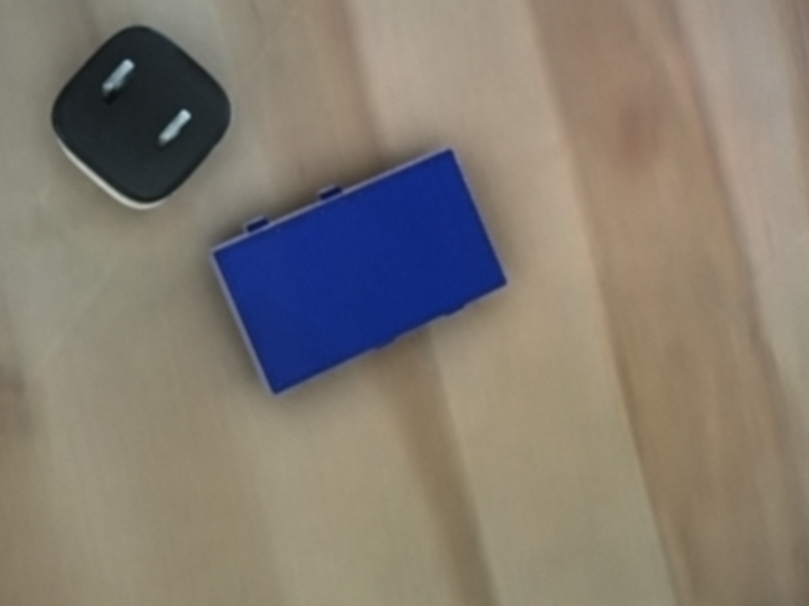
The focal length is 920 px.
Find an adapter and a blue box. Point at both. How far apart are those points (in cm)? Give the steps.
Adapter: at (134, 144), depth: about 17.1 cm
Blue box: at (339, 290), depth: about 19.8 cm
Gap across the image: about 5.0 cm
Depth gap = 19.8 - 17.1 = 2.7 cm
Total distance = sqrt(gap across the image^2 + depth gap^2) = sqrt(5.0^2 + 2.7^2) = 5.7 cm
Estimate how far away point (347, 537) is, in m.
0.21
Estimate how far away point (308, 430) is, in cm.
21.1
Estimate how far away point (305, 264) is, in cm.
19.7
